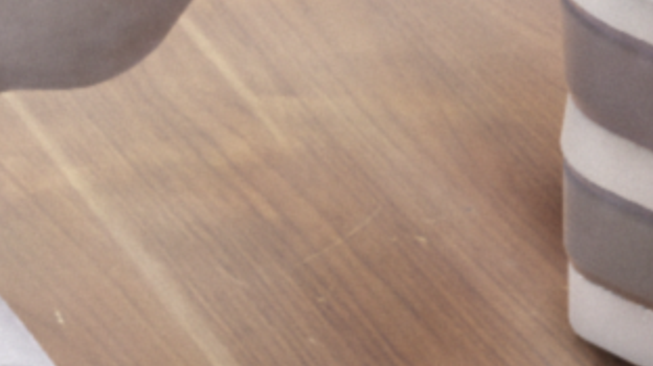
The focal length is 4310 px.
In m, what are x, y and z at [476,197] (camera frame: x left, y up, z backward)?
(-0.065, -0.006, -1.880)

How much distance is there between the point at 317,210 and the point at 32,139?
129mm

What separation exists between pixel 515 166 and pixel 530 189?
2.0cm

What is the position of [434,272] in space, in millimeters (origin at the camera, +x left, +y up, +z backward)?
(-46, -38, -1819)

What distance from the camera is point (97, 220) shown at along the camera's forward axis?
71.56 inches

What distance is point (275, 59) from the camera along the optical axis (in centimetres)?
196.6

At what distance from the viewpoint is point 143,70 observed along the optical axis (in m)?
1.940

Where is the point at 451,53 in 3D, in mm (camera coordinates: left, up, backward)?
(-58, 60, -1996)

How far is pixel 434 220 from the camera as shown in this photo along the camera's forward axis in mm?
1858

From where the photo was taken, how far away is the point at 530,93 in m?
1.973

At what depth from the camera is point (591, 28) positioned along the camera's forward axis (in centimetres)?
169.3

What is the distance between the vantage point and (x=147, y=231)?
1816mm

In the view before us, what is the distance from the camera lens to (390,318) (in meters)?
1.781

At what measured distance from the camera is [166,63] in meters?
1.948
